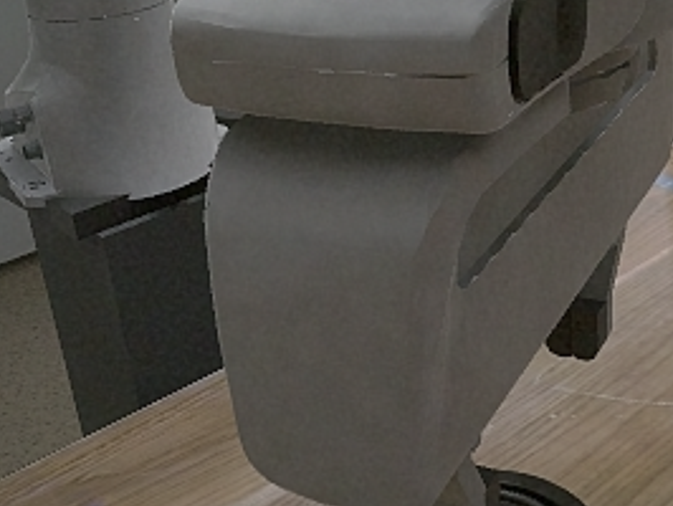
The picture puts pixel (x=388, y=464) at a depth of 19.0 centimetres.
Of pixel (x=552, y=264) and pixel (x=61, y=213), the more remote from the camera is pixel (x=61, y=213).
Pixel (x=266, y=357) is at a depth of 19.6 centimetres.
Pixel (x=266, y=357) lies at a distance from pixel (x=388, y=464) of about 2.9 centimetres.
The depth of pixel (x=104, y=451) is 57.2 centimetres.
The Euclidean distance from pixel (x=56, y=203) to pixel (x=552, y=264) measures 64.6 centimetres.
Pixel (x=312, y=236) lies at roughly 18.4 centimetres from the camera.
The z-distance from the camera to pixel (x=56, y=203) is 83.5 centimetres.
